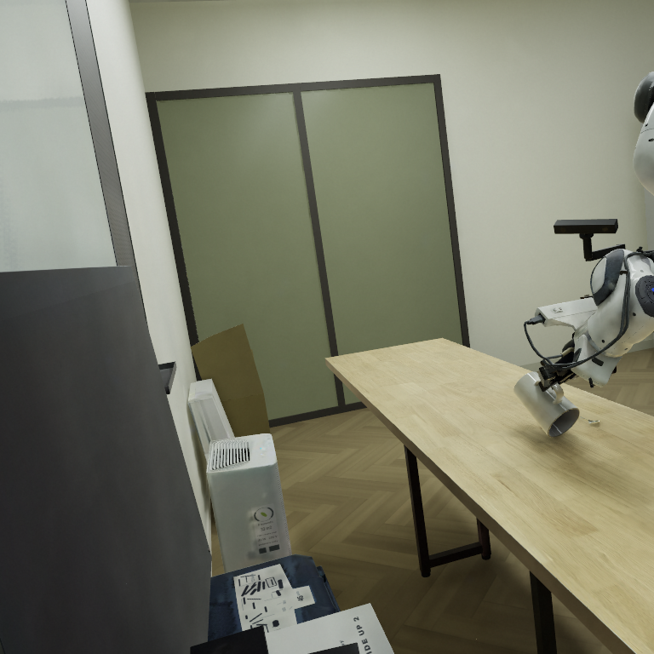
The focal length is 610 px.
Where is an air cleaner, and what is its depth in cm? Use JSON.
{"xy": [245, 484], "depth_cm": 189.6}
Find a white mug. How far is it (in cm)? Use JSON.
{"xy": [543, 404], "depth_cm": 127.0}
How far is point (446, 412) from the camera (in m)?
1.556
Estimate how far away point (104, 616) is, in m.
0.532
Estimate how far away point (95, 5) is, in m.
1.742
